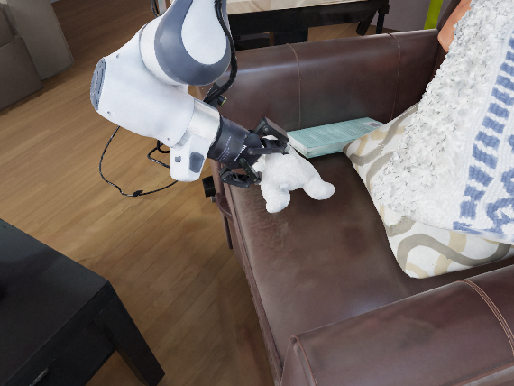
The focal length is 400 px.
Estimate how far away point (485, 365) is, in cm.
42.9
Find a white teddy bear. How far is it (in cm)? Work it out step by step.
Location: (280, 168)
Edge pixels: (260, 187), (315, 169)
Span in pixels = √((315 - 260)² + (187 - 169)²) = 58 px
True span ≈ 10.8 cm
Distance from the camera = focal length × true span / span in pixels = 400 × 10.8 / 58 = 74.5 cm
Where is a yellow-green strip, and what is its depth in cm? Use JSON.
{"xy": [431, 20], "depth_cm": 224.6}
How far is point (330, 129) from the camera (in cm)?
101.0
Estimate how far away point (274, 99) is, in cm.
96.2
